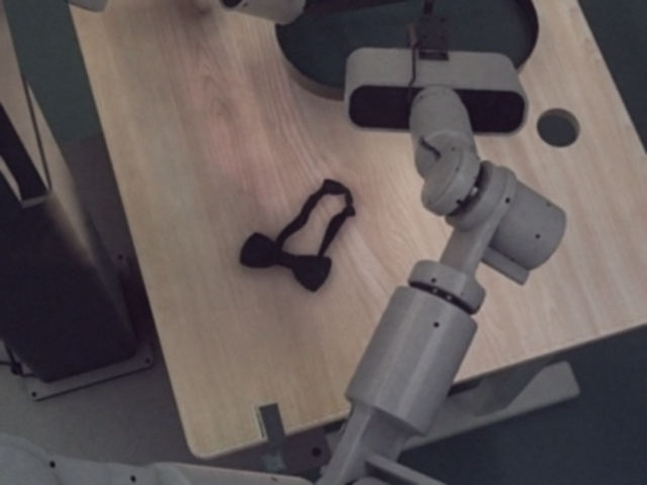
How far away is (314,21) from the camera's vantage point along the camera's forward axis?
1.255 metres

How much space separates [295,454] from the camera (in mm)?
1482

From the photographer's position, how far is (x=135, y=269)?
1.567 meters

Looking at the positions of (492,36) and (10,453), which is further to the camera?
(492,36)

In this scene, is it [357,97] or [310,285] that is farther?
[310,285]

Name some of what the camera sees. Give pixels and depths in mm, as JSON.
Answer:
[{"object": "black bow tie", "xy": [308, 275], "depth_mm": 1194}]

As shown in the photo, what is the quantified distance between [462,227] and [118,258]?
817 millimetres

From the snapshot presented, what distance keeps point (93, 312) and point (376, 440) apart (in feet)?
1.844

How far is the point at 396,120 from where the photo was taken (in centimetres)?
98.2

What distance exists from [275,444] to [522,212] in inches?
16.91

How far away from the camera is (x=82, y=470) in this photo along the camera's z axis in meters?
0.570

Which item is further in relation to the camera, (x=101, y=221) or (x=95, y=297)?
(x=101, y=221)

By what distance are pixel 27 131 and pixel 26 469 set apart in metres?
0.286

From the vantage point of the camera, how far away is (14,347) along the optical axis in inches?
51.65

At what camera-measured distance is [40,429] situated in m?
1.484

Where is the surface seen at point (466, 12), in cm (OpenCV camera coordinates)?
(16.6, -26.7, 126.8)

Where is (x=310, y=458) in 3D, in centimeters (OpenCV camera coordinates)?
(-1.7, 29.2, 148.1)

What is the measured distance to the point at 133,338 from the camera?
149.5cm
